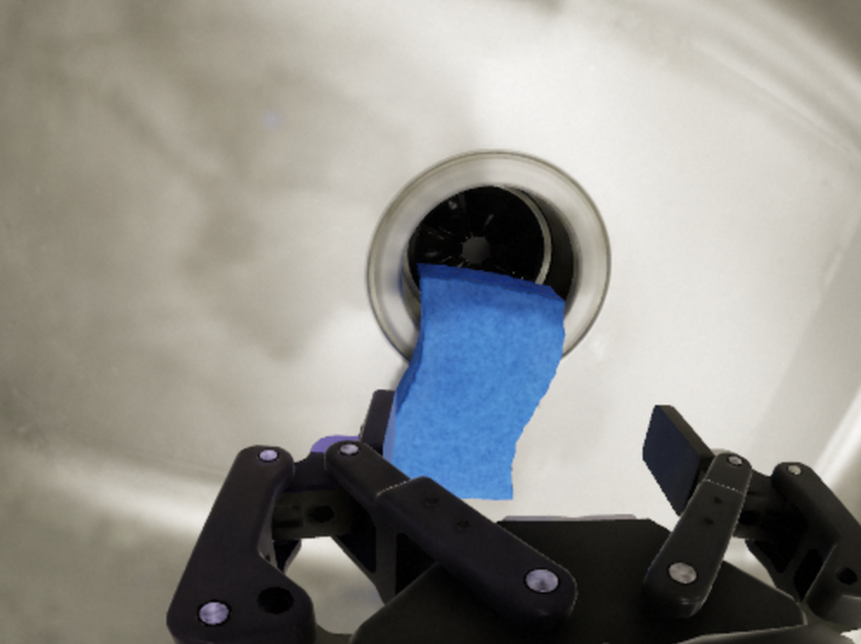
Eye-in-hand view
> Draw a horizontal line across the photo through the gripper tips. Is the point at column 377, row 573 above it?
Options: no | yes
no
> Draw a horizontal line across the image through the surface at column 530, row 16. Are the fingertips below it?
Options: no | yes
yes
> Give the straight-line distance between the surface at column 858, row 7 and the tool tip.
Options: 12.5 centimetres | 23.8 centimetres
23.8 centimetres
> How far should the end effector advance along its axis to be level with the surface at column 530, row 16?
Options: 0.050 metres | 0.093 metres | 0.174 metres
0.050 metres
